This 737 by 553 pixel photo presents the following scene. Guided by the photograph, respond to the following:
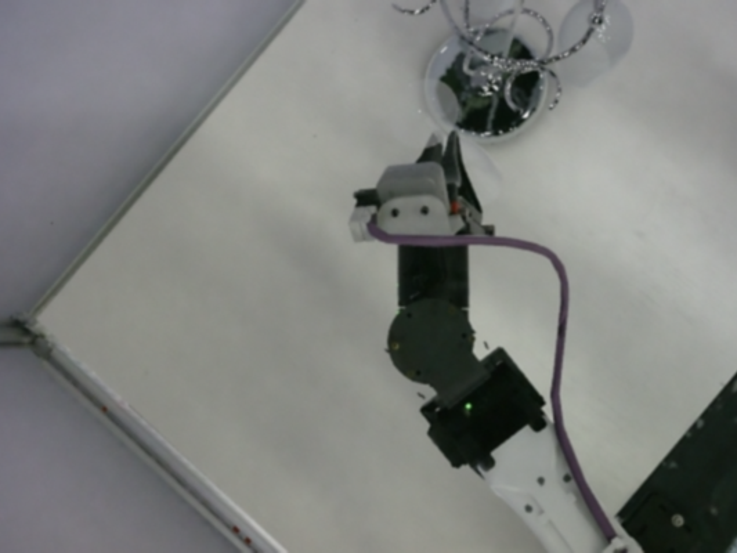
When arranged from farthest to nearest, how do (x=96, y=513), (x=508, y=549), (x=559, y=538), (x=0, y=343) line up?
(x=0, y=343) → (x=508, y=549) → (x=96, y=513) → (x=559, y=538)

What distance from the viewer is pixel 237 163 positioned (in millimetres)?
839

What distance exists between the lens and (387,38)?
831 millimetres

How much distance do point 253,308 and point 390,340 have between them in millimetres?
430

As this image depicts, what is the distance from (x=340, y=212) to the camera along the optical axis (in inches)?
32.23

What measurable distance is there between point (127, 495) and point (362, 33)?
0.643 metres

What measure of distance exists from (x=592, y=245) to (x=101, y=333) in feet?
2.063

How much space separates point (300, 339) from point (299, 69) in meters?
0.348

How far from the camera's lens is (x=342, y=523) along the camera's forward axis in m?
0.786

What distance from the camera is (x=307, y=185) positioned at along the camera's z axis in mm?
826

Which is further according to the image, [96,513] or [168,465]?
[168,465]

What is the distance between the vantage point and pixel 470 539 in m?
0.768

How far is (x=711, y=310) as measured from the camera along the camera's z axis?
0.759 metres

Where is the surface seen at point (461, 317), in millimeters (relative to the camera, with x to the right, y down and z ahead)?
(60, 26, 418)

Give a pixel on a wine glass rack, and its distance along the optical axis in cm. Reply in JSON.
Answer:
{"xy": [472, 65], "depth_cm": 79.4}

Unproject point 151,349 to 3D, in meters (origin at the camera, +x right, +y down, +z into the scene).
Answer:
(-0.276, 0.092, 0.831)

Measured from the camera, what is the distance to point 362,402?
795 mm

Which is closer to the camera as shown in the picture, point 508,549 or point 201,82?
point 508,549
